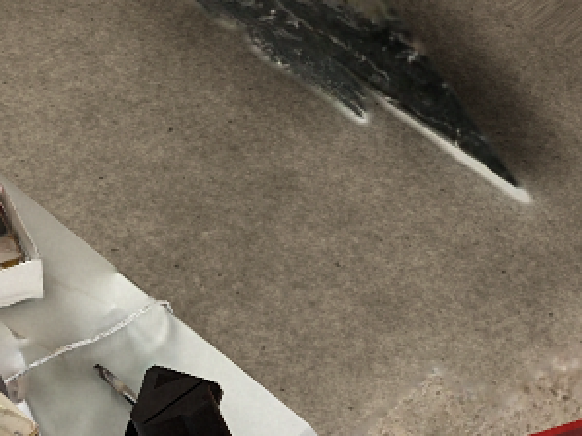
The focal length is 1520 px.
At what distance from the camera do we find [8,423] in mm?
1264

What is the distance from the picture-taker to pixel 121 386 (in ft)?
4.809

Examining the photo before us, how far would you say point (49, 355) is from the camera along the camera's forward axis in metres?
1.444

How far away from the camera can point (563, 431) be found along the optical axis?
4.607 feet

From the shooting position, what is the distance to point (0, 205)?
5.193 feet

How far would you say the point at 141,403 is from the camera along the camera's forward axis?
1.070 m
